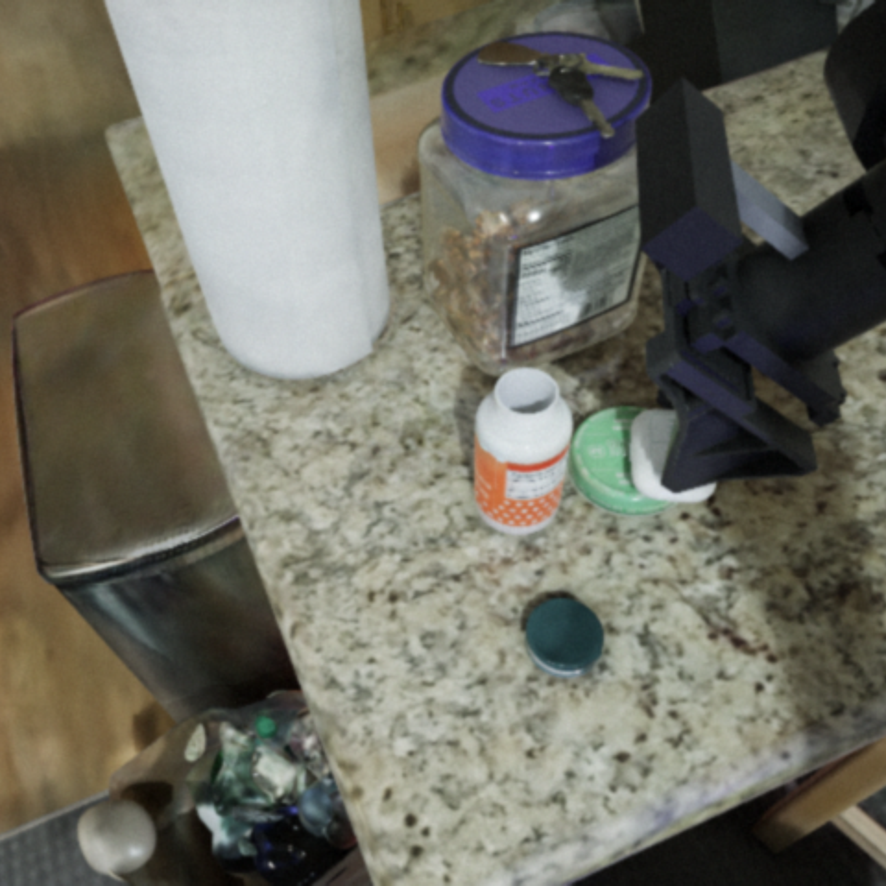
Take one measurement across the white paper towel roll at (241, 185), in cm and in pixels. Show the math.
True span: about 12.8 cm
Endpoints: (168, 193), (376, 172)
Apparent span = sqrt((376 - 168)^2 + (193 - 172)^2) = 209 px
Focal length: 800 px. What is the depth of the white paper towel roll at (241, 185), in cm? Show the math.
Depth = focal length * true span / apparent span = 800 * 12.8 / 209 = 49.0 cm
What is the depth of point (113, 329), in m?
1.089
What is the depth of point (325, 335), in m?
0.541
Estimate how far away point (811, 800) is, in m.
1.013
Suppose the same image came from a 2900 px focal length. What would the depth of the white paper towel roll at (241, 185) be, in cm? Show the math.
Depth = focal length * true span / apparent span = 2900 * 12.8 / 209 = 177.6 cm
